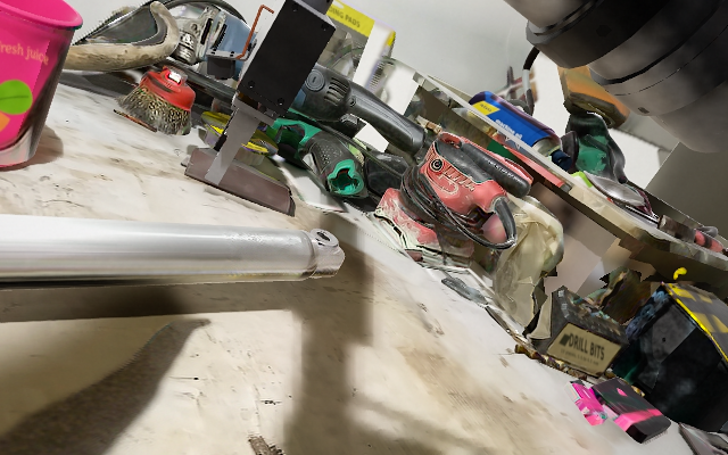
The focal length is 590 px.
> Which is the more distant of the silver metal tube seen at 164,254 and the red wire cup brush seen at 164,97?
the red wire cup brush
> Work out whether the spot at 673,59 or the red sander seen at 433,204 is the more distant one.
the red sander seen at 433,204
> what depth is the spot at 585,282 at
25.3 inches
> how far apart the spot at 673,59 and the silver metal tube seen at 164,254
10.4 inches
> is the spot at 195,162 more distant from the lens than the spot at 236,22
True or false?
false
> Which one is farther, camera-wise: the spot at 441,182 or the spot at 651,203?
the spot at 651,203
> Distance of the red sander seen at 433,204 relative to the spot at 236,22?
11.6 inches
